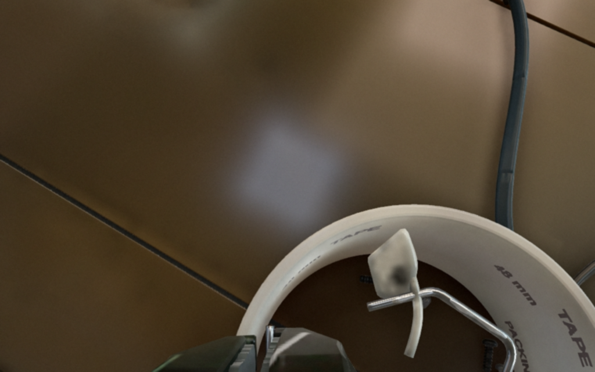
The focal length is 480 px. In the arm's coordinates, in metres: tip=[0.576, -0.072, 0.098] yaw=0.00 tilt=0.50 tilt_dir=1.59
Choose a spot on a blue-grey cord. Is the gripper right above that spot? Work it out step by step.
Blue-grey cord: pixel (522, 63)
Where the gripper would land: (286, 340)
Error right in the image ≈ 0.083 m
Error up in the image ≈ 0.093 m
Image right, in the arm's axes = (cos(yaw), sin(yaw)) = (cos(0.00), sin(0.00)) = (1.000, 0.000)
Image up, in the arm's axes = (-sin(yaw), cos(yaw)) = (0.000, 1.000)
Move = error right · image right + error up · image up = 0.083 · (1.000, 0.000) + 0.093 · (0.000, 1.000) = (0.083, 0.093) m
Goal = tip + move = (0.576, -0.072) + (0.083, 0.093) = (0.659, 0.021) m
Distance to move = √(0.083² + 0.093²) = 0.125 m
Lined up (within 0.02 m)? 0.125 ≥ 0.02, so no
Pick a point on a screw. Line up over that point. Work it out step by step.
Screw: pixel (488, 349)
Where the gripper would land: (286, 340)
Error right in the image ≈ 0.062 m
Error up in the image ≈ -0.003 m
Image right, in the arm's axes = (cos(yaw), sin(yaw)) = (cos(0.00), sin(0.00)) = (1.000, 0.000)
Image up, in the arm's axes = (-sin(yaw), cos(yaw)) = (0.000, 1.000)
Move = error right · image right + error up · image up = 0.062 · (1.000, 0.000) + (-0.003) · (0.000, 1.000) = (0.062, -0.003) m
Goal = tip + move = (0.576, -0.072) + (0.062, -0.003) = (0.638, -0.075) m
Distance to move = √(0.062² + (-0.003)²) = 0.062 m
Already lined up (within 0.02 m)? 0.062 ≥ 0.02, so no
